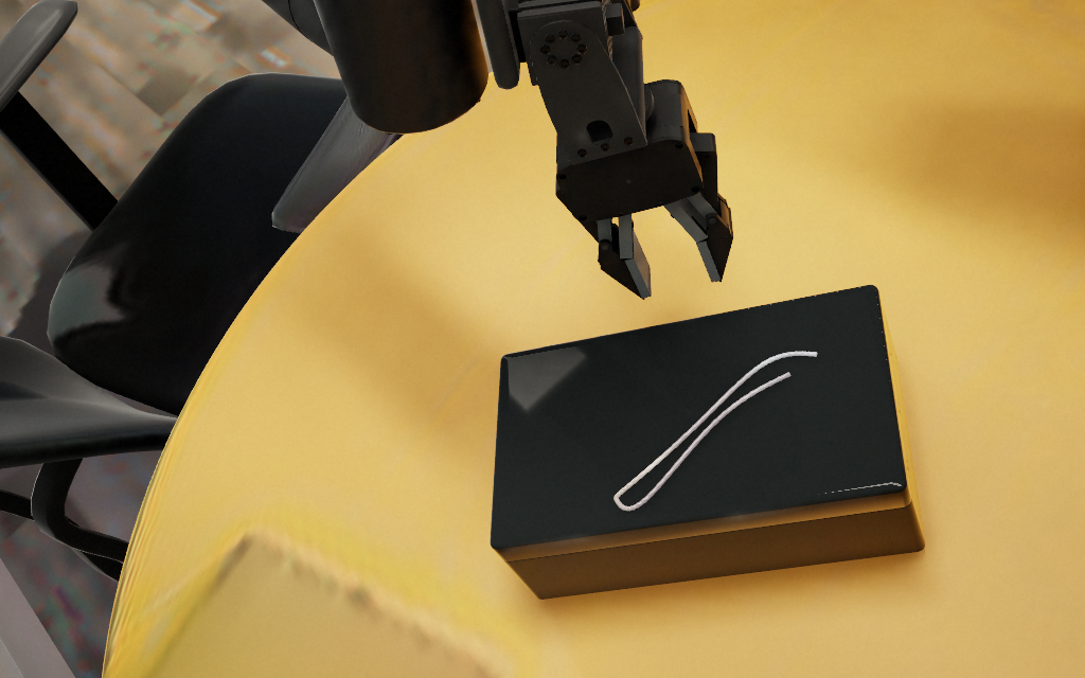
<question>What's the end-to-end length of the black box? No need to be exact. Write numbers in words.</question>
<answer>Twenty-five centimetres</answer>
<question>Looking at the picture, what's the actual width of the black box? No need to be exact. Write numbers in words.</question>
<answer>Sixteen centimetres</answer>
